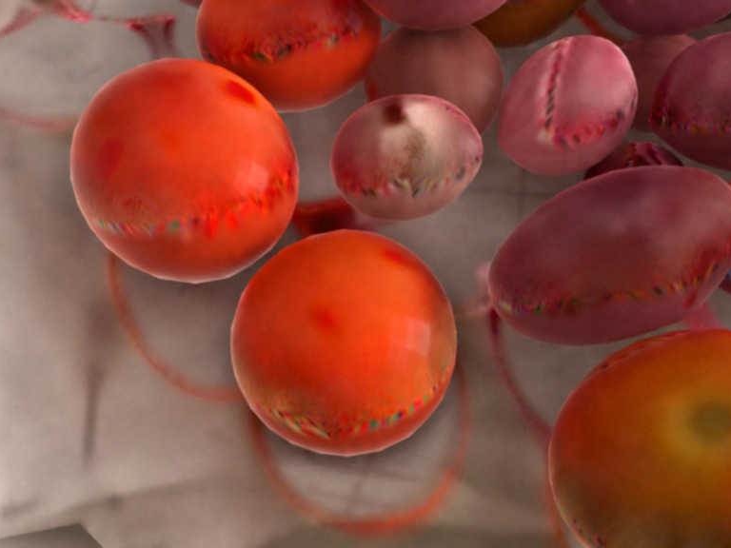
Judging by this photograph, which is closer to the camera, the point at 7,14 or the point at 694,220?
the point at 694,220

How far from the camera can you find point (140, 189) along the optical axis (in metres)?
0.10

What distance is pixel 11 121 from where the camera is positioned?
0.14m

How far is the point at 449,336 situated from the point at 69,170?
103mm

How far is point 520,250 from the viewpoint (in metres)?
0.12

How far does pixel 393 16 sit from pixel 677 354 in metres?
0.09

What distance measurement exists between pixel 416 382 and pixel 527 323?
0.03 m

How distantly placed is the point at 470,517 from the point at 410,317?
47mm

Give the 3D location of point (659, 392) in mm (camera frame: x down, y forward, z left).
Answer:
(20, 104, -51)

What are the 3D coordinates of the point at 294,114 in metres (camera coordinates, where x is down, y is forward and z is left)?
(-0.045, 0.162, 0.020)

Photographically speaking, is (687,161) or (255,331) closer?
(255,331)

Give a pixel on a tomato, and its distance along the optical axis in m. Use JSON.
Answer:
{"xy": [172, 162], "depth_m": 0.104}

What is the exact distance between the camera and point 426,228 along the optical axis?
14.7 cm

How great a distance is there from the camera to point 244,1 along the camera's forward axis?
4.99 inches

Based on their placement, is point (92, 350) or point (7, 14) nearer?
point (92, 350)

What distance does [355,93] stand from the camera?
0.534ft

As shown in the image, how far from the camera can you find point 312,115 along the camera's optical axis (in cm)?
16.2

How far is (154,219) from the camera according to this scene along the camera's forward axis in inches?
4.17
